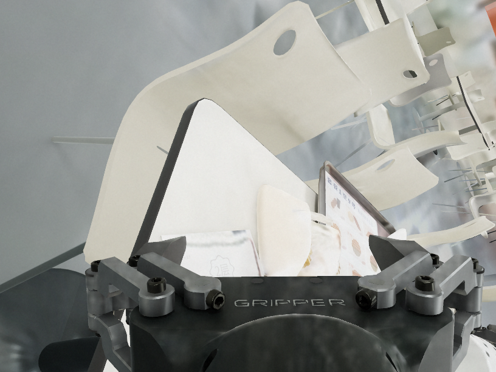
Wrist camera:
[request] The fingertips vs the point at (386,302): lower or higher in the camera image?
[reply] higher
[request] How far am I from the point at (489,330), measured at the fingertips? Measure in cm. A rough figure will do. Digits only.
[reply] 43
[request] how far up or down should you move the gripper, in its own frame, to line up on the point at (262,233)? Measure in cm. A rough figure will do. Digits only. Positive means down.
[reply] 12
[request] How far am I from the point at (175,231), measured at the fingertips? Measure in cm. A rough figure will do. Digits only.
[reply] 29
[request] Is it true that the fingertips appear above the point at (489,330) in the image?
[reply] yes
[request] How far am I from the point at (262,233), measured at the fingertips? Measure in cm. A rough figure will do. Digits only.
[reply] 40
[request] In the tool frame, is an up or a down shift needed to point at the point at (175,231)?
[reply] down
